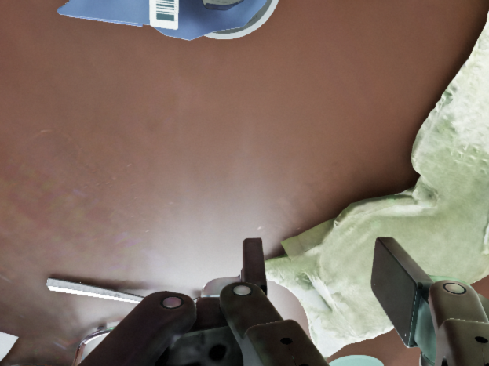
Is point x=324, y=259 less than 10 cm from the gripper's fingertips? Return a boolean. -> false
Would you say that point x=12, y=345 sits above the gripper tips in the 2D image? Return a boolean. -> False.
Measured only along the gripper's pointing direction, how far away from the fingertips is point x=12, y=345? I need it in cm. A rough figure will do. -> Around 25 cm to go.
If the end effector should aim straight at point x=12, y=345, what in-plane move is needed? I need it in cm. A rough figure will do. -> Go 26 cm left and 22 cm down.
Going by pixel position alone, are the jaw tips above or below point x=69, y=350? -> In the photo, the jaw tips are above point x=69, y=350.
